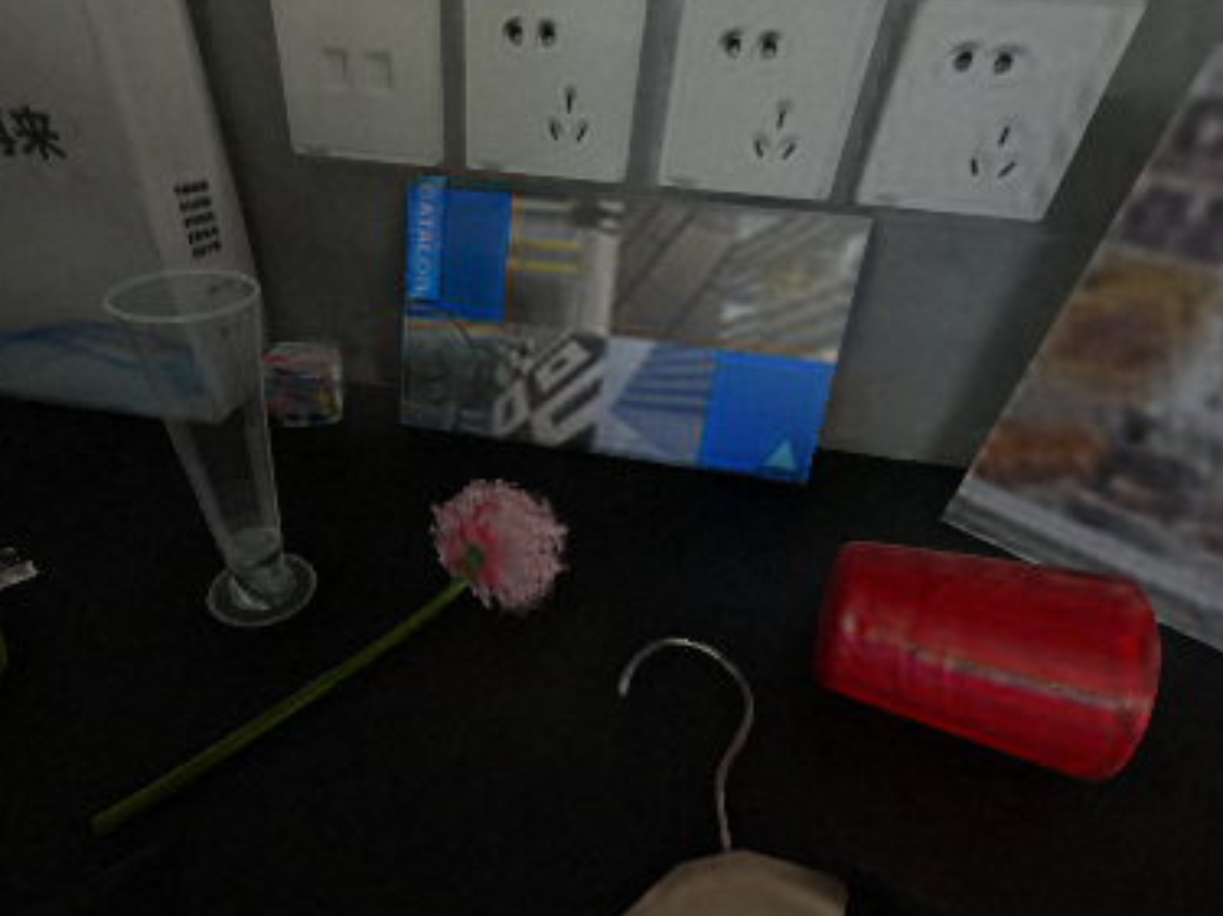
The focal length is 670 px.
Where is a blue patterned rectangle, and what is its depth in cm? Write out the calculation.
Location: (741, 350)
Endpoints: (404, 309), (837, 350)
Size in pixels = sqrt((837 - 404)**2 + (350 - 309)**2) = 435 px
Real size ~ 25.0 cm
Distance = focal length * real size / size in pixels = 670 * 25.0 / 435 = 38.5 cm
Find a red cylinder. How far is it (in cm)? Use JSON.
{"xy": [1084, 679], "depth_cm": 21.3}
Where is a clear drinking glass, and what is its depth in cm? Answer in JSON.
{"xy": [210, 386], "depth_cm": 22.6}
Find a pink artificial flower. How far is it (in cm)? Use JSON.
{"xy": [500, 523], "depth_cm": 28.8}
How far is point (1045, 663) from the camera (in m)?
0.218
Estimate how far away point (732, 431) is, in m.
0.393
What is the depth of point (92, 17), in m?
0.290
